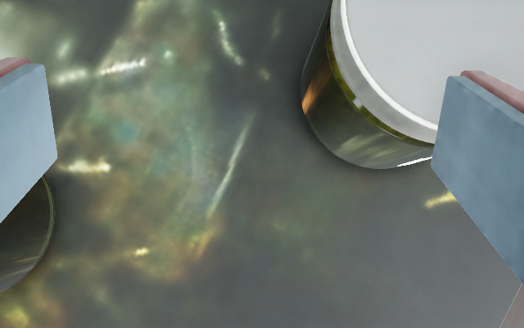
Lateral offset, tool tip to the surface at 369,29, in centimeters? That's 3.4 cm right.
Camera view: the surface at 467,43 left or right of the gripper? Easy: right.
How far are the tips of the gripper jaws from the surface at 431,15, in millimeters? approx 66 mm
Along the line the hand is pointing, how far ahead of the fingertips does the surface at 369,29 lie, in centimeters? Something like 3.6 cm.
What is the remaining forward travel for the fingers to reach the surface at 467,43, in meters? 0.035 m or so.
